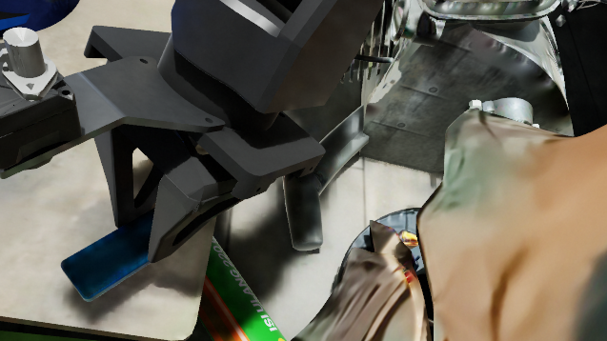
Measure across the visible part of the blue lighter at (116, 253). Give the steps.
Actual size ~ 2.5 cm
Opposite edges: (106, 235), (130, 276)
Size in pixels = sqrt((130 - 106)**2 + (276 - 235)**2) = 48 px
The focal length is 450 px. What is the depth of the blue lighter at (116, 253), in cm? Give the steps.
Distance from the camera = focal length * actual size / size in pixels = 450 * 2.5 / 48 = 23.4 cm
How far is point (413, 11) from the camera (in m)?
0.41
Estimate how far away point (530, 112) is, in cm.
51.6
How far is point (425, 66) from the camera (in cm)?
47.3
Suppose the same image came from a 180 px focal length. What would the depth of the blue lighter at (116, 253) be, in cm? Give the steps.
Distance from the camera = focal length * actual size / size in pixels = 180 * 2.5 / 48 = 9.4 cm
